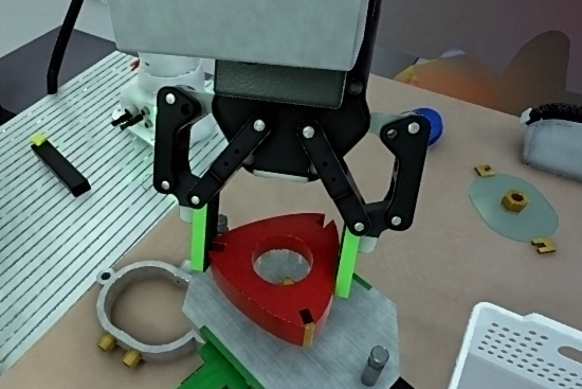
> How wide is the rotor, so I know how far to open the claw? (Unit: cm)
7.2
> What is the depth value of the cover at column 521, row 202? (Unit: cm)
56.4
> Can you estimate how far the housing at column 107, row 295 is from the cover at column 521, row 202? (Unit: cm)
52.7
